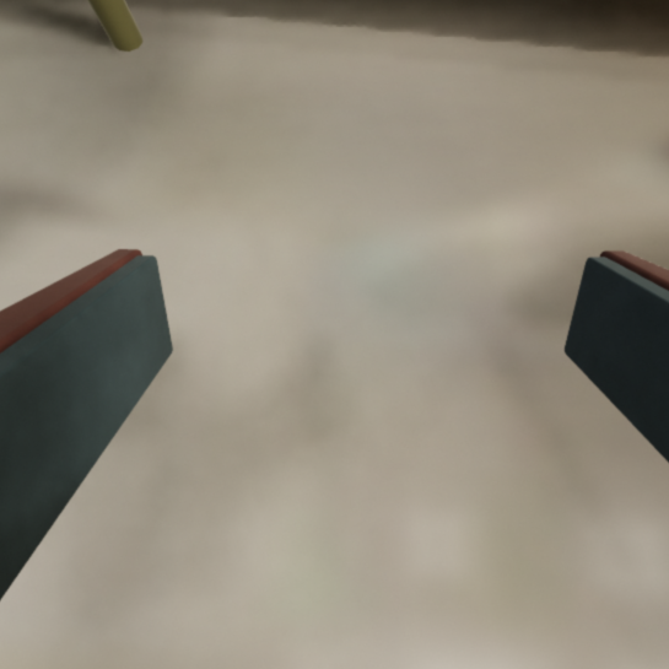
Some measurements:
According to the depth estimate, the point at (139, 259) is 8.6 cm from the camera.
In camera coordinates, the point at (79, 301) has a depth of 6.7 cm.
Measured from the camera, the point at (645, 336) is 7.1 cm away.
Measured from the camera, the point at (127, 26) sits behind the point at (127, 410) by 31.2 cm.
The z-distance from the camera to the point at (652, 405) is 6.8 cm.
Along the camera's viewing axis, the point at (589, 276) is 8.8 cm out.
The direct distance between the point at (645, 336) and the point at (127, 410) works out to 7.9 cm.
